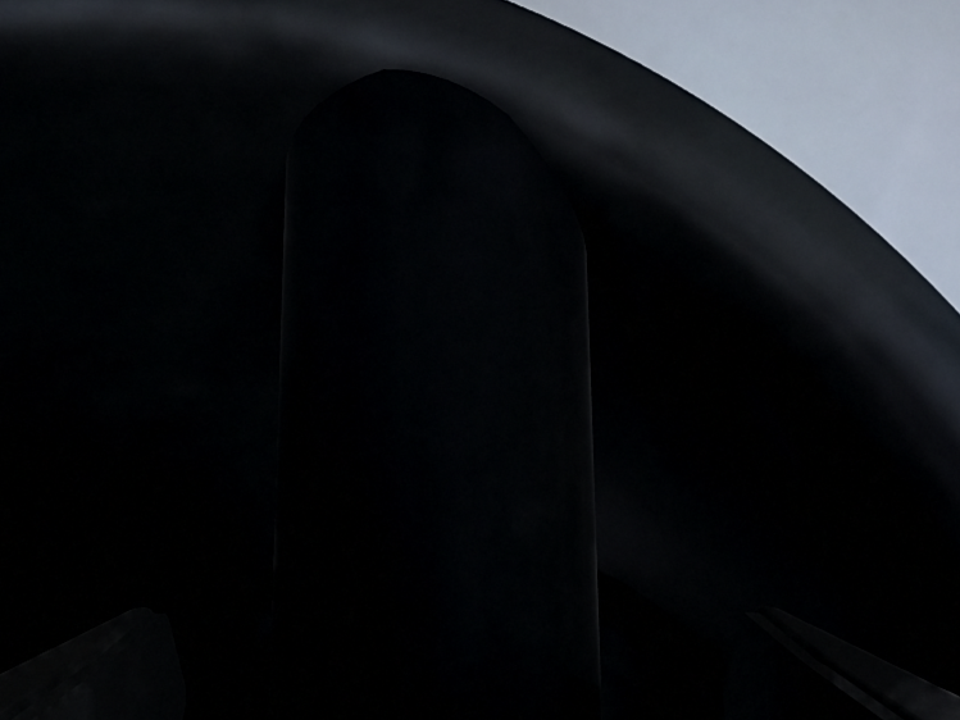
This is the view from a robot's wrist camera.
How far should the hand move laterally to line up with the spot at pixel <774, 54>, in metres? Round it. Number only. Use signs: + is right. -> 0.06
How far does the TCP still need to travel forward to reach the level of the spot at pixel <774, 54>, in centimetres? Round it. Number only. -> 17
